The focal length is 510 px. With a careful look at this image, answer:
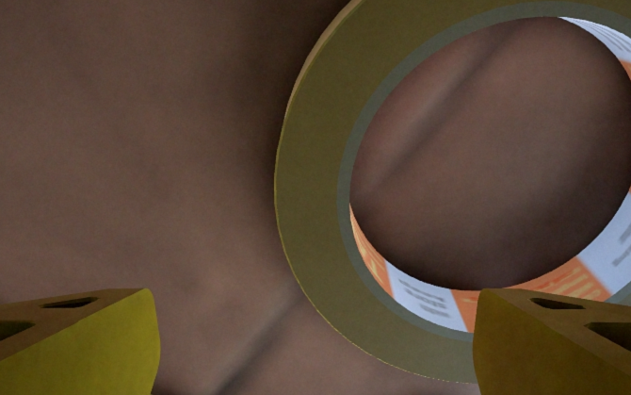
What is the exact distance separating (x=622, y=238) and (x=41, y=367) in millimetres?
131

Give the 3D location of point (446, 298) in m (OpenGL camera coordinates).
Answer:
(0.036, -0.027, -0.139)

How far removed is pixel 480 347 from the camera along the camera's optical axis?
0.258 feet

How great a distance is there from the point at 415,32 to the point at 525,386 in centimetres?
6.6

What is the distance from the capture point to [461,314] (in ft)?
0.436

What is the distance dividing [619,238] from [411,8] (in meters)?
0.083

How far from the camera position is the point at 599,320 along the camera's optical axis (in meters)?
0.058

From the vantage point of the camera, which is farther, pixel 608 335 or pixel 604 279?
pixel 604 279

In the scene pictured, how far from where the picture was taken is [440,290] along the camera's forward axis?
141 mm

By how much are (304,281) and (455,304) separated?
44 millimetres

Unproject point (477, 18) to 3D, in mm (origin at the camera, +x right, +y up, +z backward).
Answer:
(31, 34, -97)

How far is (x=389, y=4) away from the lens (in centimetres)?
9.6

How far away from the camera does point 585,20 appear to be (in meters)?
0.097

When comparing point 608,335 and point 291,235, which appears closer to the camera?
point 608,335

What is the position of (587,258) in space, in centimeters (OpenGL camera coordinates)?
(7.3, -1.6, -13.5)

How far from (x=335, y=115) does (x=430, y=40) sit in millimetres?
24

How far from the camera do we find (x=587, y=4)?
9.5 centimetres

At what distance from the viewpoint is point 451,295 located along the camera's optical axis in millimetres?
141

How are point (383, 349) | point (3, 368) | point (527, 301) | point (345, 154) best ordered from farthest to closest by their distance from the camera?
point (383, 349)
point (345, 154)
point (527, 301)
point (3, 368)

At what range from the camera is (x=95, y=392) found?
0.064m

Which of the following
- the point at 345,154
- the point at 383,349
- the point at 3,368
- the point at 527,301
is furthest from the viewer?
the point at 383,349

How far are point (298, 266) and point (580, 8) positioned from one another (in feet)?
0.258
